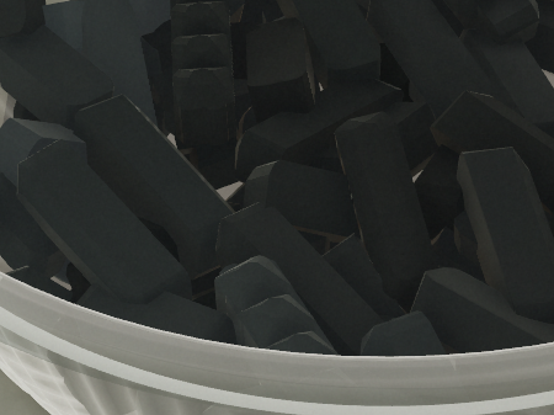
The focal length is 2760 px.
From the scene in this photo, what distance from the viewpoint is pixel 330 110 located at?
0.34 meters

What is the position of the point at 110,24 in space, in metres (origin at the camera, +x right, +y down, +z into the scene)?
(-0.021, -0.024, 0.354)

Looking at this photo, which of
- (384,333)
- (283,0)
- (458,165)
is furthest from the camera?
(283,0)

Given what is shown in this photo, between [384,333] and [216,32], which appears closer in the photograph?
[384,333]

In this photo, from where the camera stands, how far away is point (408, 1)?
359mm

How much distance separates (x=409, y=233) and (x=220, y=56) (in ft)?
0.12

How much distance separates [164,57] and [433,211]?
47 mm

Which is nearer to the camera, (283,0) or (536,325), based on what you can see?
(536,325)

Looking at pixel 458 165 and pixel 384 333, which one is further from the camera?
pixel 458 165

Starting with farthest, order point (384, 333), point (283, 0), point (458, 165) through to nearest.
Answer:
point (283, 0) → point (458, 165) → point (384, 333)

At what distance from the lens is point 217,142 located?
0.34 m

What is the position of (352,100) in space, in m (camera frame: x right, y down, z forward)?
(0.010, -0.013, 0.347)

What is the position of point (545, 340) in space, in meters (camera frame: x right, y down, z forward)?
(0.030, 0.015, 0.310)

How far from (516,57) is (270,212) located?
46 mm

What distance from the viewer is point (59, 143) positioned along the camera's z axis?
13.13 inches

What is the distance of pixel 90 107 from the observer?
0.34 m

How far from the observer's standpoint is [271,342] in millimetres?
310

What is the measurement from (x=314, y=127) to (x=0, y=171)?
3.9 centimetres

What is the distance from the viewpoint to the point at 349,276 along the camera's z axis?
32.5 cm

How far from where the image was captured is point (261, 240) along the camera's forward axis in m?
0.32

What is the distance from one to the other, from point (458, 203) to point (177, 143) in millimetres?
38

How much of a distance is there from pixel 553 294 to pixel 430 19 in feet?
0.18

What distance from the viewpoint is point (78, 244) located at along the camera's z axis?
32.6cm
